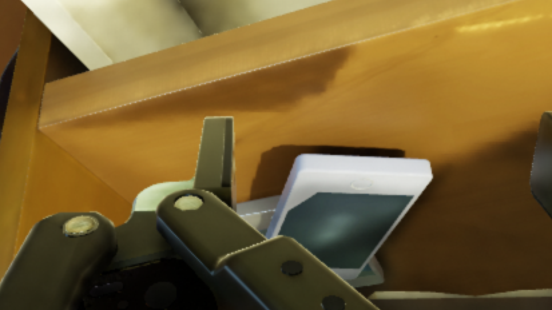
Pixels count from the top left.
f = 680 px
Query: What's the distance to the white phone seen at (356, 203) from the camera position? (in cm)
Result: About 27.3 cm
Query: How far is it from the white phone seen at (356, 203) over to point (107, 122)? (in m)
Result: About 0.102 m
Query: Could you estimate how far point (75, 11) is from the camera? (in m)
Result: About 0.251 m
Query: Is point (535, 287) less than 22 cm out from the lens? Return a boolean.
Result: False
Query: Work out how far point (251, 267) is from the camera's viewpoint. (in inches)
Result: About 3.7 in
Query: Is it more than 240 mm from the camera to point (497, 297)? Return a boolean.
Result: False
